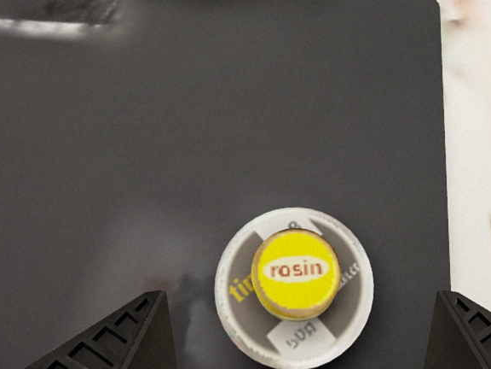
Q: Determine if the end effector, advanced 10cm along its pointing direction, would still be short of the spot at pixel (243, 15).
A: Yes
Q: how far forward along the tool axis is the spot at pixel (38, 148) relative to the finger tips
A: Roughly 11.2cm
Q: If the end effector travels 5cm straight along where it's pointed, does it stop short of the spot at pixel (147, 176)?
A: Yes
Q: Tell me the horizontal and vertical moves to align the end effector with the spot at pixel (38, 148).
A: 13.3cm left; 1.3cm up
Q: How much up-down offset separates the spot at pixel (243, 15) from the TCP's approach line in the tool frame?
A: 7.9cm up
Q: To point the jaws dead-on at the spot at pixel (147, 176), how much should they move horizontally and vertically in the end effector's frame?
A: 7.4cm left; 0.2cm up
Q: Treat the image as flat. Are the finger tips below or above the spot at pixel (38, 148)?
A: Below
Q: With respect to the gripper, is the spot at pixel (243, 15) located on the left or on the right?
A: Left
